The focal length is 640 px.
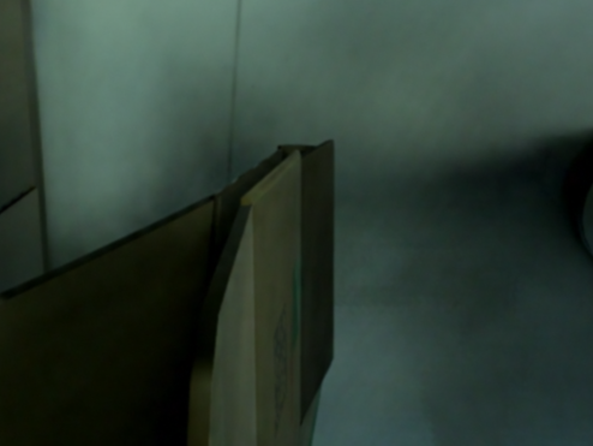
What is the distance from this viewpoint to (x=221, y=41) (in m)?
0.59

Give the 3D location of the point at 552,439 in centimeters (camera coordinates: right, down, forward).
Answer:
(29.8, 25.2, 73.6)

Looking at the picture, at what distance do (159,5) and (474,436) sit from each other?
57.5 centimetres

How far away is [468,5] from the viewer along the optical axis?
0.58 m

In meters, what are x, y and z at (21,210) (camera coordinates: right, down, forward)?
(-0.238, -0.009, 0.549)

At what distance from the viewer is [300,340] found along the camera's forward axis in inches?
13.39

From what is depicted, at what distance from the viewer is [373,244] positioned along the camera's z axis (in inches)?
25.91

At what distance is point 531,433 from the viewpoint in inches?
28.90

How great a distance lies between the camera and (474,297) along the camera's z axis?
0.68 m

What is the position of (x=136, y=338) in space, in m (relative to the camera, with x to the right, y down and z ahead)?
(-0.037, 0.027, 0.145)

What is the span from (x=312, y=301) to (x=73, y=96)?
1.221ft

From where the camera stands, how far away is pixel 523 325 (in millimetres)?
687

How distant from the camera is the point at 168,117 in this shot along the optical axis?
61.7 centimetres

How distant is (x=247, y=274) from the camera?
0.15m
